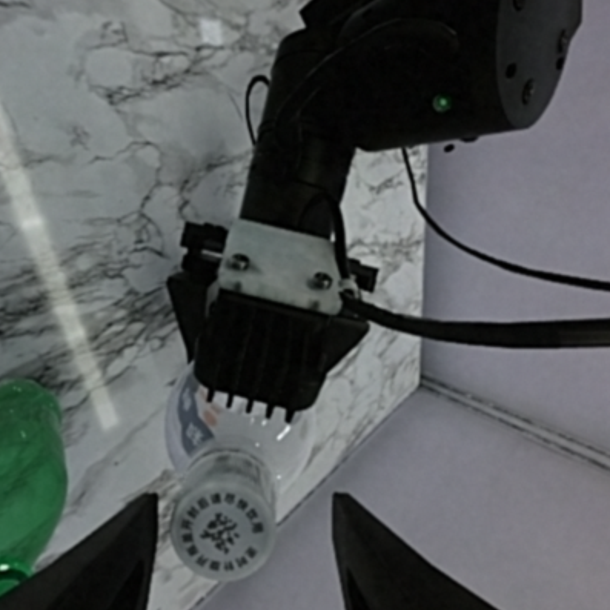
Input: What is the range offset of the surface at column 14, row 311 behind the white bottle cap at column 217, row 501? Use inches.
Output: About 3.9 inches
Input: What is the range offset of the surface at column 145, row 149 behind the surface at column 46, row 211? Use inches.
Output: About 1.4 inches
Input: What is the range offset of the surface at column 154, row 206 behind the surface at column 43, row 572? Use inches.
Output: About 7.3 inches
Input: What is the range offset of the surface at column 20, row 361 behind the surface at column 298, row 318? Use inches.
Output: About 4.3 inches
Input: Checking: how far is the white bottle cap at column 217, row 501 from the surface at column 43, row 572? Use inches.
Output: About 1.6 inches
